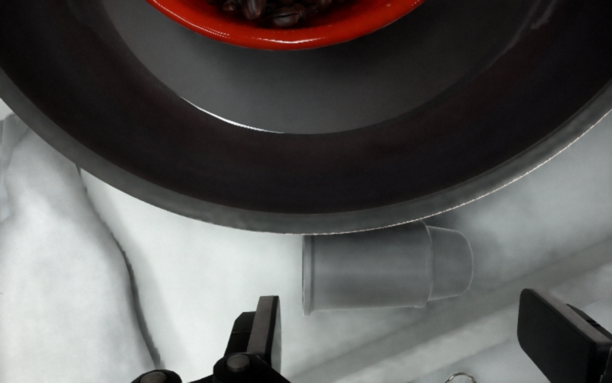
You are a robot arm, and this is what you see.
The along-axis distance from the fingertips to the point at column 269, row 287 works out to two inches.
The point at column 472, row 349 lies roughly two inches from the fingertips.
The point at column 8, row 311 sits eight inches from the camera.
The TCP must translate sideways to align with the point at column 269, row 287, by two inches to the left.
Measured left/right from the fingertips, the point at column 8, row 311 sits six inches to the left.
